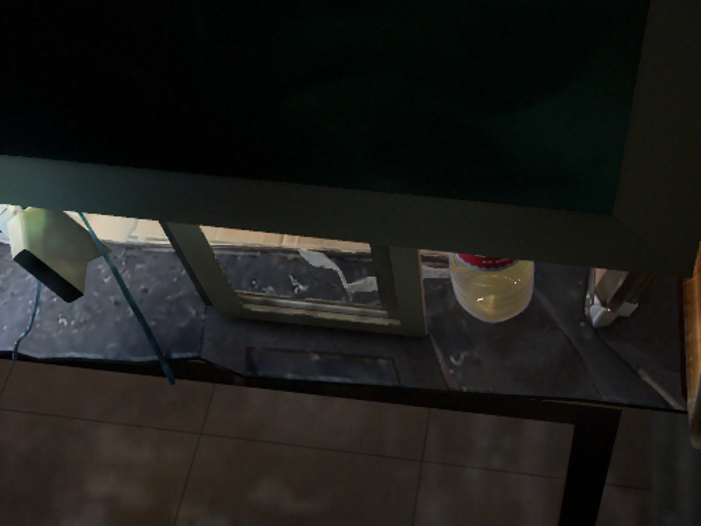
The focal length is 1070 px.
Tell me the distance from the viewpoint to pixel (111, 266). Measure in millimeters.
1172 millimetres.
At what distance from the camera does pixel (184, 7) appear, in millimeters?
837 millimetres.
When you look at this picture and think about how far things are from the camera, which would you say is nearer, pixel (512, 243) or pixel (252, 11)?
Pixel (252, 11).
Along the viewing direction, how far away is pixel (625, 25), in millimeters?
775 millimetres.
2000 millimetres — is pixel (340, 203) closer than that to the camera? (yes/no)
Yes.
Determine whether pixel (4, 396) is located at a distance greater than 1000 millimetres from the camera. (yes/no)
Yes.
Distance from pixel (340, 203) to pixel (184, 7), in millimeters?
234 millimetres.
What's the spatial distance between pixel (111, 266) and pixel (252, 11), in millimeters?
439 millimetres.
